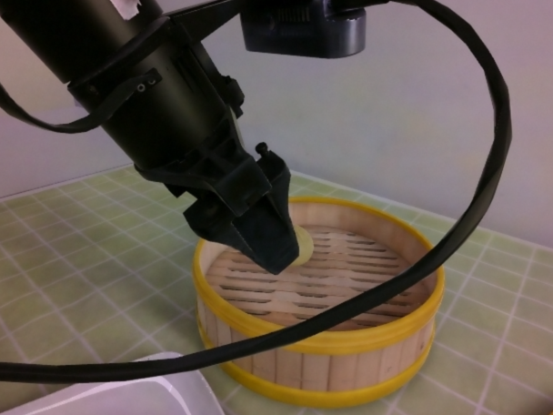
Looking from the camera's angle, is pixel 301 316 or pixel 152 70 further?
pixel 301 316

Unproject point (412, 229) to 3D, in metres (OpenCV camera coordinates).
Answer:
(0.134, 0.022, 0.350)

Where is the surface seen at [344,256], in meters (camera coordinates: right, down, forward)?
(0.072, 0.051, 0.376)

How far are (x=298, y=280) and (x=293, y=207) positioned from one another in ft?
0.35

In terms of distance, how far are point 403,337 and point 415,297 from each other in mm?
87

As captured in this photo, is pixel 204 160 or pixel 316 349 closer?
pixel 204 160

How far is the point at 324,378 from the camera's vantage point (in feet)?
0.80

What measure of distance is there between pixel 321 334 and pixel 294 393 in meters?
0.06

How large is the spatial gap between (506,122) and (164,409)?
0.26 m

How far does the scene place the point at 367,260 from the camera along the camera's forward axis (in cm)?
36.9

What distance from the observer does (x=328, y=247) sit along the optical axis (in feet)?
1.29

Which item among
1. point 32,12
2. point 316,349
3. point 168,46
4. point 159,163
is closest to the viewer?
point 32,12

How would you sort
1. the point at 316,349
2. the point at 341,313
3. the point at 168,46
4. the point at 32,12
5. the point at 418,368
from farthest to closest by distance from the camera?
the point at 418,368 → the point at 316,349 → the point at 168,46 → the point at 32,12 → the point at 341,313

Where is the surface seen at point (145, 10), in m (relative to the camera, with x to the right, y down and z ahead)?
(-0.055, -0.082, 0.147)

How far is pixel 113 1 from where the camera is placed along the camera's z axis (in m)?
0.14

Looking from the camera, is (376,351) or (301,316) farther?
(301,316)

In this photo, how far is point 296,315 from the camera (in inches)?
11.83

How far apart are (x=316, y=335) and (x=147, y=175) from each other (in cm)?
14.2

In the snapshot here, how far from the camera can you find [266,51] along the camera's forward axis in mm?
185

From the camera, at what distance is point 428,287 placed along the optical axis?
32.2 cm

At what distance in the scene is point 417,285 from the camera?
33.5 cm

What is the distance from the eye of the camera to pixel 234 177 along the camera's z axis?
0.14 meters

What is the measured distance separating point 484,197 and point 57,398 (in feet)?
0.94
